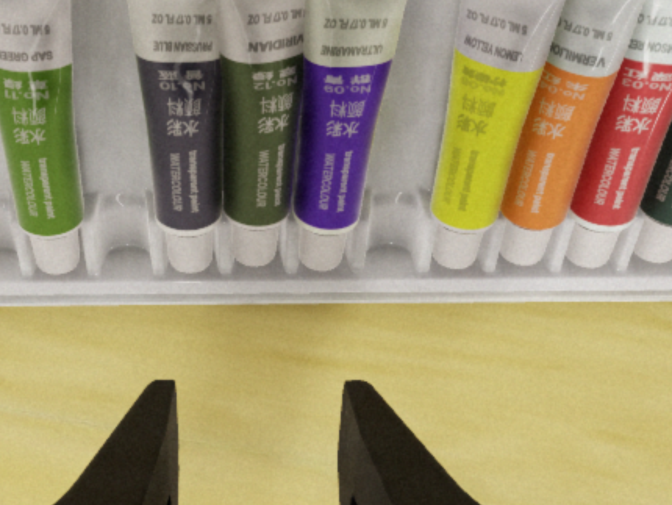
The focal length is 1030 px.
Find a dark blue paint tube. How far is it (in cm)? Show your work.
Location: (161, 3)
Edges: (140, 91), (221, 79)
Size in pixels = √((221 - 140)² + (91 - 79)²) = 82 px
True size ≈ 1.4 cm
Distance = focal length × true size / size in pixels = 1030 × 1.4 / 82 = 17.6 cm
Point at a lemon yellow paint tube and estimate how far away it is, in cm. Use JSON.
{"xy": [494, 10], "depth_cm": 16.1}
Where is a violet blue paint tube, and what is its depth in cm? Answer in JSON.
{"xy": [346, 74], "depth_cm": 16.6}
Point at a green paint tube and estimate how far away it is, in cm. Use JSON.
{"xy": [25, 32], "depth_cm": 16.3}
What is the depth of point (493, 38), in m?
0.164
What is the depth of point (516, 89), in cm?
16.7
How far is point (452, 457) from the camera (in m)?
0.266
